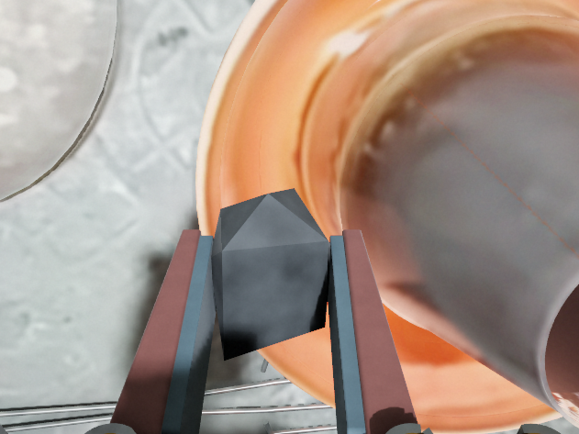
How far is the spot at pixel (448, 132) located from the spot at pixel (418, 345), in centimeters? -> 20.4 centimeters
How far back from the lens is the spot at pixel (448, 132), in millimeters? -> 297 millimeters
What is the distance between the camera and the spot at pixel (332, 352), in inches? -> 6.0 inches
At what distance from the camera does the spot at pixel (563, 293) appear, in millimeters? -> 229 millimeters
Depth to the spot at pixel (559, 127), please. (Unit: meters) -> 0.269 meters
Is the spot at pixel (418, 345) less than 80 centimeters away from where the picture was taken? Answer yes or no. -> Yes
